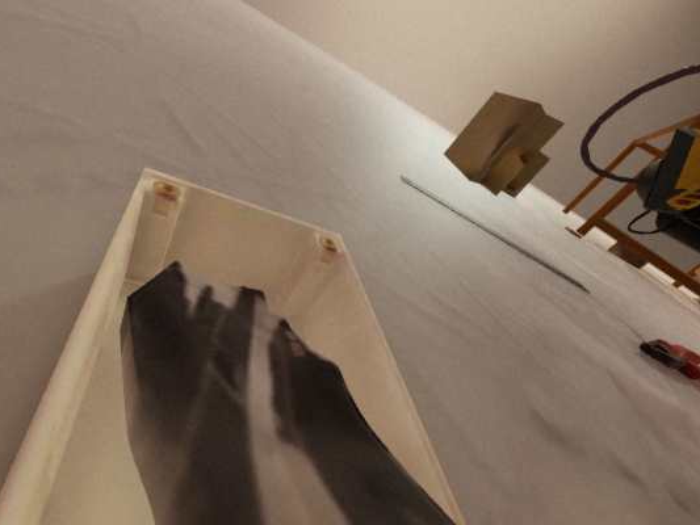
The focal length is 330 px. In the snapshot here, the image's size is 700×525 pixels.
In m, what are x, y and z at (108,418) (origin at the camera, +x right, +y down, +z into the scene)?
(-0.054, 0.035, 0.070)

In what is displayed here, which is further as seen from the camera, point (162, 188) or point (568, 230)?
point (568, 230)

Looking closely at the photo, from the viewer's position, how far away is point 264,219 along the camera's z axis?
11.1cm

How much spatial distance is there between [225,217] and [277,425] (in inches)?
2.75

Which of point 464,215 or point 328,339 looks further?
point 464,215

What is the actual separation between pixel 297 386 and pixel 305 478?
0.099 ft

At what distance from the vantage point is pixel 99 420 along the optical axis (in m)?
0.07

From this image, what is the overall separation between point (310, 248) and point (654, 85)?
42.3 cm

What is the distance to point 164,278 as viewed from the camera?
8.3cm

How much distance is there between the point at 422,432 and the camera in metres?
0.07

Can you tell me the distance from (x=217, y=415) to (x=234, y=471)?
0.051 feet

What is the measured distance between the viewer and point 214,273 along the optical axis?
0.12 metres

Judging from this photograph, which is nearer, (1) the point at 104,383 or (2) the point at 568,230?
(1) the point at 104,383

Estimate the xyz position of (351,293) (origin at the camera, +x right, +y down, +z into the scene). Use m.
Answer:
(0.000, 0.010, 0.107)

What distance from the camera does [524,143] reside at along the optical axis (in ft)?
2.88

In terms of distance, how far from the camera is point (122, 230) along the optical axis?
0.07m

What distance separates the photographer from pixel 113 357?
3.17 inches
